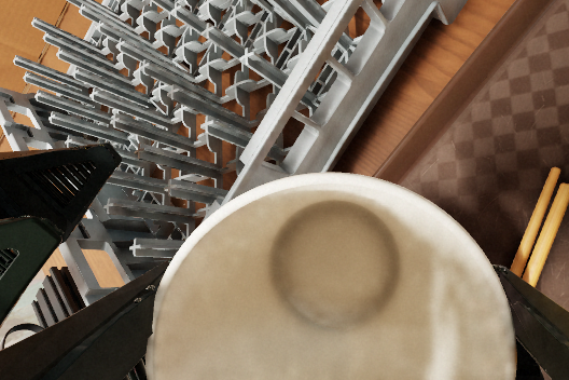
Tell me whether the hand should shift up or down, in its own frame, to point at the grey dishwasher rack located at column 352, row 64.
up

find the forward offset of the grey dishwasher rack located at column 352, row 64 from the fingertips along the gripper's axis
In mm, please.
181

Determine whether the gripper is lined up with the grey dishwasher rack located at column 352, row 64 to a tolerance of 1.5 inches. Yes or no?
yes

